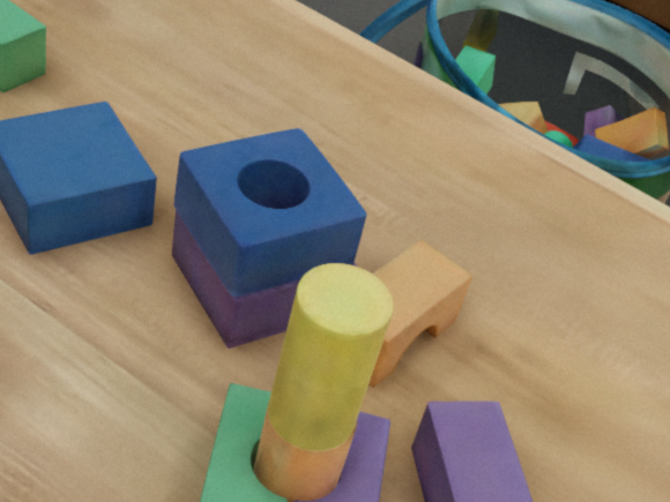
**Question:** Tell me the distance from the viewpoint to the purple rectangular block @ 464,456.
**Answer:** Looks like 52.1 cm.

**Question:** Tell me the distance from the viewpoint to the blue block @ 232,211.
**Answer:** Looks like 55.6 cm.

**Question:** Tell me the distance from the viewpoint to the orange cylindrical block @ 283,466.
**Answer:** Looks like 47.4 cm.

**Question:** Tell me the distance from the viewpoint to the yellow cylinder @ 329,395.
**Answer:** Looks like 43.5 cm.

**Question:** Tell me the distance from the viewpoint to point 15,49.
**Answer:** Looks like 69.3 cm.

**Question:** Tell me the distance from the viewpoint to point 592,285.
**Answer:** Looks like 68.1 cm.

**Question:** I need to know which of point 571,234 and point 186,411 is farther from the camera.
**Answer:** Point 571,234 sits farther back.

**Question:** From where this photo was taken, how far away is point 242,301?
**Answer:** Its depth is about 56.7 cm.

